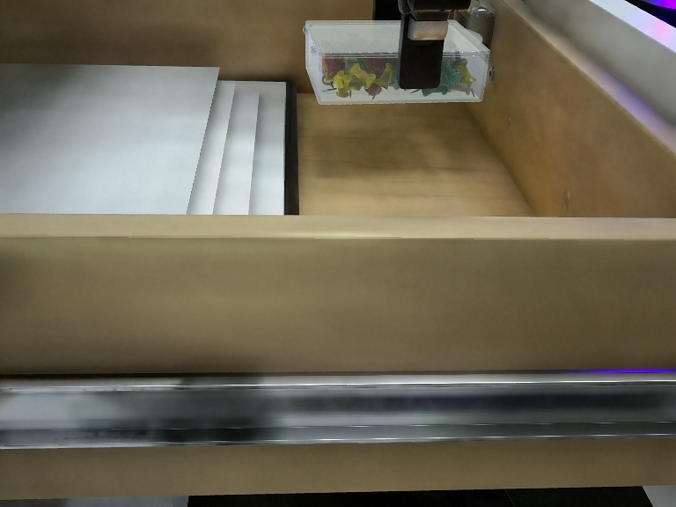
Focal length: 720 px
(1) From the camera's point of view, which is nearer: the point at x=403, y=474 or the point at x=569, y=297?
Solution: the point at x=569, y=297
(2) What's the depth to the point at x=571, y=287, in cm?
Solution: 19.9 centimetres
(3) For my depth test, please say which of the point at x=504, y=69 and the point at x=131, y=357 is the farther object.
Solution: the point at x=504, y=69
(4) Tell me the distance between the camera and the point at x=157, y=69. Report lengths in cm.
Solution: 46.0 centimetres
(5) Tell me the distance between the point at x=403, y=474 and the point at x=157, y=69. Report lengths in cm.
Solution: 32.4 centimetres
(6) In this photo, does the point at x=71, y=208 lie less than 10 centimetres from the point the shot was taken from? (yes/no)
Solution: no
(7) Could you tell me how far apart the point at x=131, y=357 and the point at x=71, y=208 really are, in cm?
Solution: 12.1 centimetres
